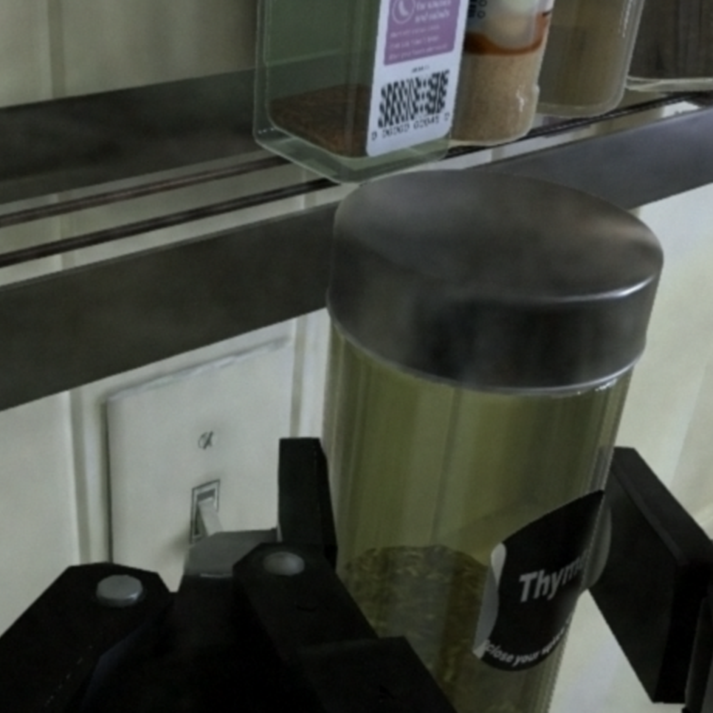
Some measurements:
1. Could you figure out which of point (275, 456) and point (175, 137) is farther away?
point (275, 456)
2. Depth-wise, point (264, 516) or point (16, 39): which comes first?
point (16, 39)
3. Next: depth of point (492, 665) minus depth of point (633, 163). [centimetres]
-12.6
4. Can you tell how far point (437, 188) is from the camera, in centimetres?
15.4
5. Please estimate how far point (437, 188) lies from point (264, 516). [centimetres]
25.1
